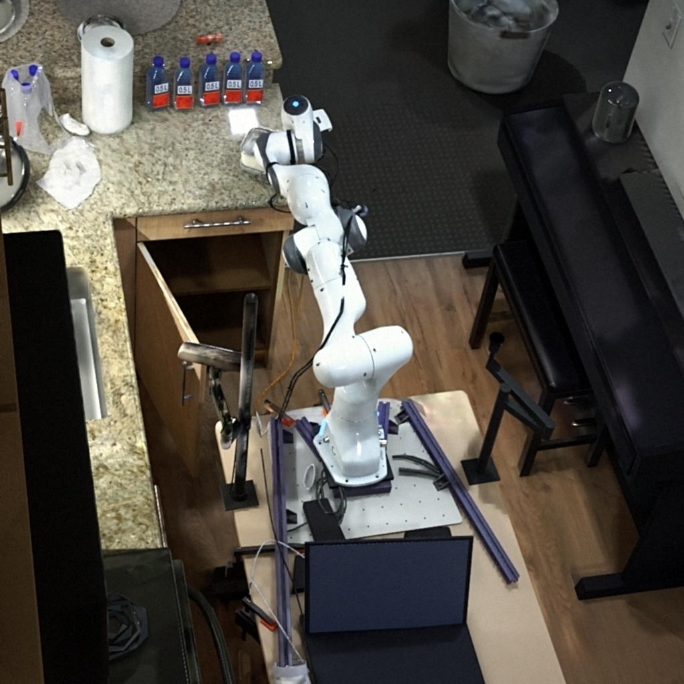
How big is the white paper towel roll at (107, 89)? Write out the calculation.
Physical size ≈ 31.9 cm
Endpoints: (107, 25), (107, 134)
Size in the image = 134 - 25 = 109 px
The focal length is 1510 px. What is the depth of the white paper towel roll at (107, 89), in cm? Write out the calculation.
Depth = focal length · physical size / size in the image = 1510 · 31.9 / 109 = 441.9 cm
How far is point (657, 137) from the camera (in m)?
4.750
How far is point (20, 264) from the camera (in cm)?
260.8
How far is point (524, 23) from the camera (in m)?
5.933
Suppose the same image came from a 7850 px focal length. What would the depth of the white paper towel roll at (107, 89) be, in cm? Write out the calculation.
Depth = focal length · physical size / size in the image = 7850 · 31.9 / 109 = 2297.4 cm
